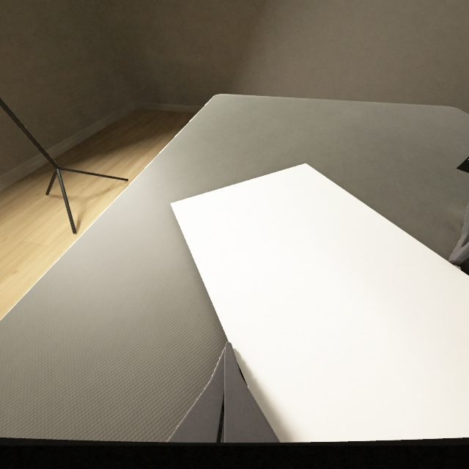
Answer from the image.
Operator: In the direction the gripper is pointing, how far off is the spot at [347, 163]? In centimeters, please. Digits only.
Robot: 19.6
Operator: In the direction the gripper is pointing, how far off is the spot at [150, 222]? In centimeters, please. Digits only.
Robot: 10.0
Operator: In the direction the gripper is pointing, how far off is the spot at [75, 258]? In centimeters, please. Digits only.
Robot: 6.4
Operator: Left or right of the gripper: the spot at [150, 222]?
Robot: left
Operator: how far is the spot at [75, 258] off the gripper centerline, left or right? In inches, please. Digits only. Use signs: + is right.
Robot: -5.8
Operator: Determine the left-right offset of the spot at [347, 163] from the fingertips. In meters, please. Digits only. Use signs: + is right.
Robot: +0.179
